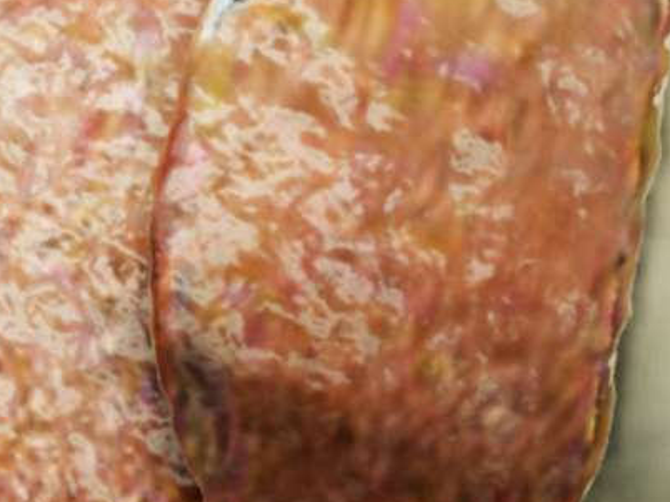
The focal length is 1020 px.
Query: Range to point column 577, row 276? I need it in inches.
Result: 5.0 in or so.
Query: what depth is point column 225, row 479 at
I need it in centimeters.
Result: 12.8 cm.
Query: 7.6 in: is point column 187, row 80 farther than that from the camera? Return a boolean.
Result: False
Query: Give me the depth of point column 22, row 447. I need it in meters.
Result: Its depth is about 0.144 m.
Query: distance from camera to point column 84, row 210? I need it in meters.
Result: Roughly 0.140 m from the viewpoint.
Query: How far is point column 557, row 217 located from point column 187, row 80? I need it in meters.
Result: Looks like 0.049 m.
